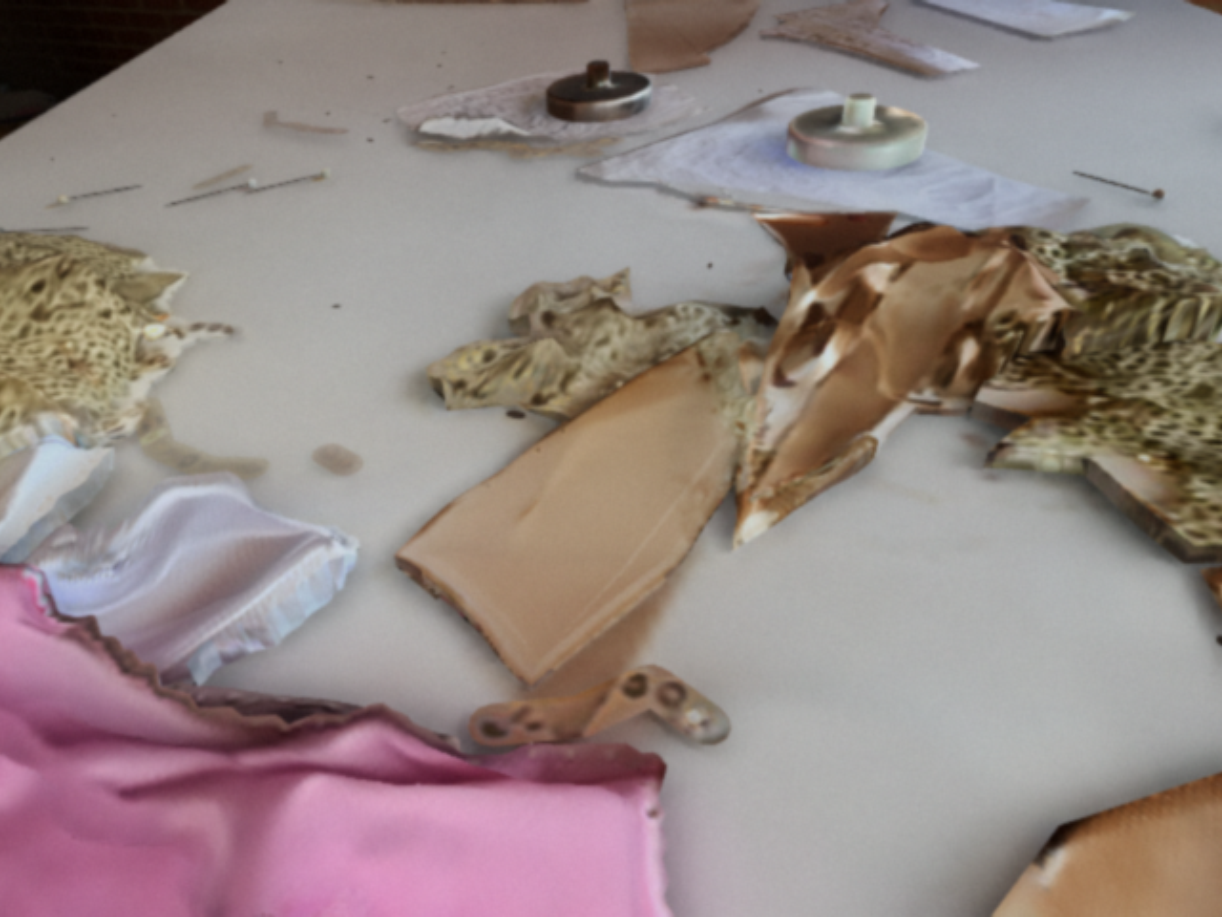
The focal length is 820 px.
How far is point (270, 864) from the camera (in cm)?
14.1
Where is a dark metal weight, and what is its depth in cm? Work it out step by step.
Position in the image: (594, 102)
Edge pixels: (546, 91), (650, 91)
Apparent span = 650 - 546 = 104 px
Physical span ~ 6.7 cm
Depth = focal length * physical span / apparent span = 820 * 6.7 / 104 = 52.8 cm
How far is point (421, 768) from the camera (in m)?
0.162
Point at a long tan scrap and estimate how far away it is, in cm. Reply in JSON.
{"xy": [514, 575], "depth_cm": 22.3}
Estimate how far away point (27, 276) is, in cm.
31.9
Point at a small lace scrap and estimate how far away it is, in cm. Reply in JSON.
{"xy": [554, 383], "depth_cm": 29.3}
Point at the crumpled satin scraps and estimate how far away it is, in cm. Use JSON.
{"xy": [930, 358], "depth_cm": 27.5}
